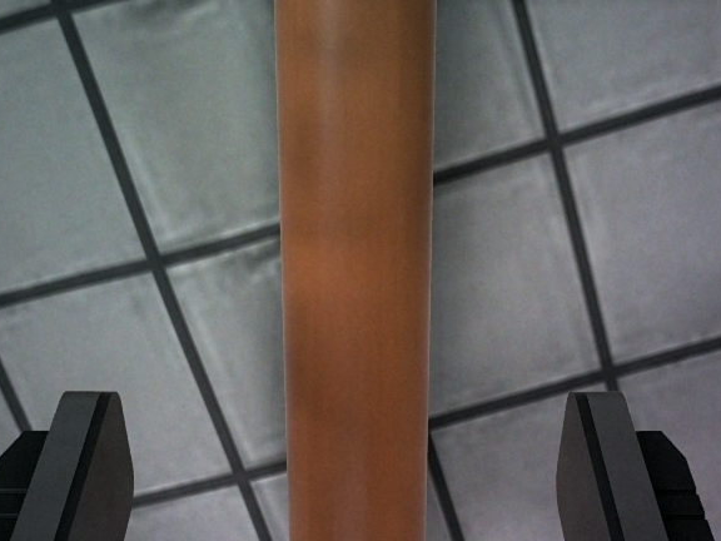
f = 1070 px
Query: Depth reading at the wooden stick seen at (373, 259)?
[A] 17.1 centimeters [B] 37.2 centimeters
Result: A
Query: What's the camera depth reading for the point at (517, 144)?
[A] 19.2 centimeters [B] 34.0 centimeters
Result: A
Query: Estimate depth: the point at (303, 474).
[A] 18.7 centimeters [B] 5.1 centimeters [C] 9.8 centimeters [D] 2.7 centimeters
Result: A
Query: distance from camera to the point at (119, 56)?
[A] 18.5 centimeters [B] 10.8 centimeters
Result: A
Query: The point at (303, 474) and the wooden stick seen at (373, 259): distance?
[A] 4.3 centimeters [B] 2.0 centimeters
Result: A
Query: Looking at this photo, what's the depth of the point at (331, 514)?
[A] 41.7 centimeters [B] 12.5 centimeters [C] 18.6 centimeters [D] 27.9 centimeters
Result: C
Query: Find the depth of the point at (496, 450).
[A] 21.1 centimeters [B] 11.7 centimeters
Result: A
